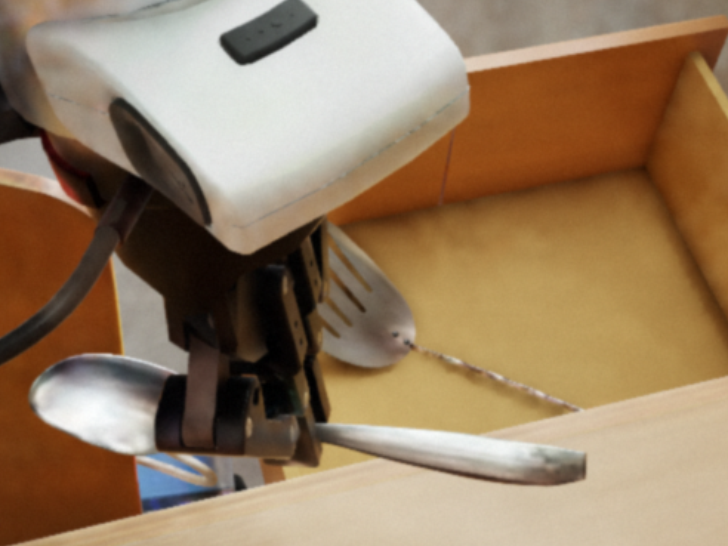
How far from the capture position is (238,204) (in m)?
0.228

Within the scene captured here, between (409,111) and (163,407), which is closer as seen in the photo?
(409,111)

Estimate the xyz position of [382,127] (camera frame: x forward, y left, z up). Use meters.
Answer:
(0.238, -0.004, 0.029)

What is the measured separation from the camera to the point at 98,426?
1.422ft

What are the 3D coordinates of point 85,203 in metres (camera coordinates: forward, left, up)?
(0.301, 0.072, 0.018)

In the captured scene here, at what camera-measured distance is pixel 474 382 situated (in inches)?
27.71

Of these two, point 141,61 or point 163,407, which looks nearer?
point 141,61

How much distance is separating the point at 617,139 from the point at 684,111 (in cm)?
5.1

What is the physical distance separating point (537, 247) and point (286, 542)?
355 mm

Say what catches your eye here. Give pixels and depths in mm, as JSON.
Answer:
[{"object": "metal spoon", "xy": [74, 403], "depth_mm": 438}, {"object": "metal spatula", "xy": [378, 335], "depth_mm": 713}]

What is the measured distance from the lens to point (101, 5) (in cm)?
24.3

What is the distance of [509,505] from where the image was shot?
0.481 metres

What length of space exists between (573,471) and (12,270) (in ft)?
0.877

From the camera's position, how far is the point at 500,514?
0.479 meters

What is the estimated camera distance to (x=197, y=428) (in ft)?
1.068

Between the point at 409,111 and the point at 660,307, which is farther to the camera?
the point at 660,307

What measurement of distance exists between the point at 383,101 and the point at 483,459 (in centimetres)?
21.9

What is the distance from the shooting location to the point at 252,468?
127.9 cm
